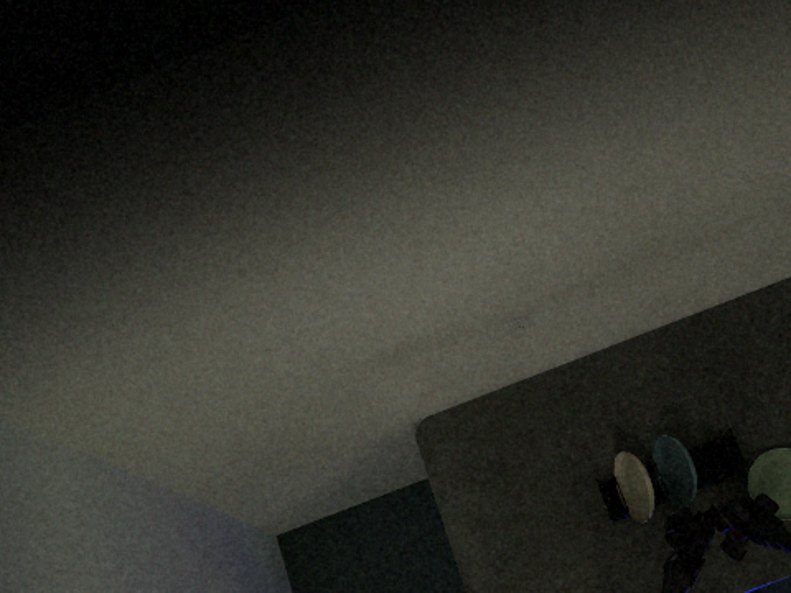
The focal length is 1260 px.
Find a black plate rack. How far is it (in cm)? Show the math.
Pixel: (707, 463)
Edge pixels: (708, 439), (723, 479)
Span in pixels = √((723 - 708)² + (479 - 439)²) = 43 px
True span ≈ 11.5 cm
Depth = focal length × true span / span in pixels = 1260 × 11.5 / 43 = 337.0 cm
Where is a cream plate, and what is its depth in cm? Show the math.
Pixel: (628, 470)
Edge pixels: (623, 451), (645, 520)
Span in pixels = √((645 - 623)² + (520 - 451)²) = 72 px
True span ≈ 19.3 cm
Depth = focal length × true span / span in pixels = 1260 × 19.3 / 72 = 337.8 cm
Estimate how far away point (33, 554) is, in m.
2.565
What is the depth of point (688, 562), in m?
3.059
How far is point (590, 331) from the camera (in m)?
3.474
